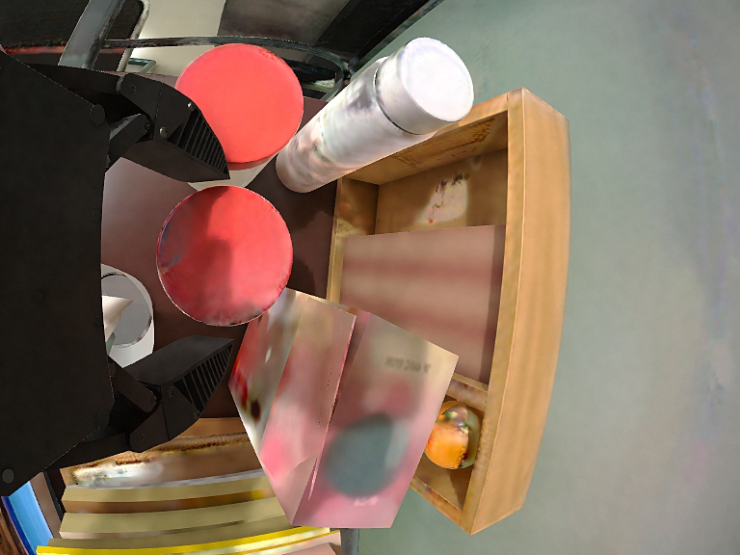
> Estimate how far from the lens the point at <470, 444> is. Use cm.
16.2
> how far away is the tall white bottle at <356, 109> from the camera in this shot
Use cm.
15.4
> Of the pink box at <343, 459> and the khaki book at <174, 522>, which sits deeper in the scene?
khaki book
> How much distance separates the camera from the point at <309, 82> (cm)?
40.9
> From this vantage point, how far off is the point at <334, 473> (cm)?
12.4
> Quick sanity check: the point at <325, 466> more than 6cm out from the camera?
Yep.
